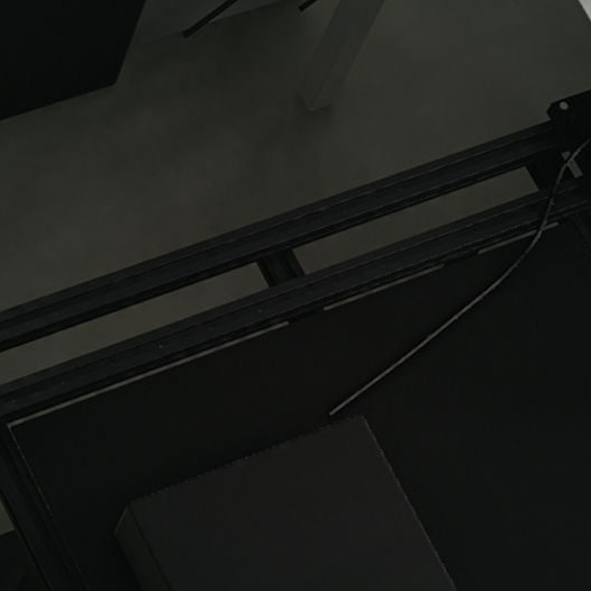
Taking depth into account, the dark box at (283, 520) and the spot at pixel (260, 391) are 0.6 ft apart.
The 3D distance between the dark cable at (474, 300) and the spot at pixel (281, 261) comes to 0.7 ft.
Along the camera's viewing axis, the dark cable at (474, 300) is 9.2 ft out.
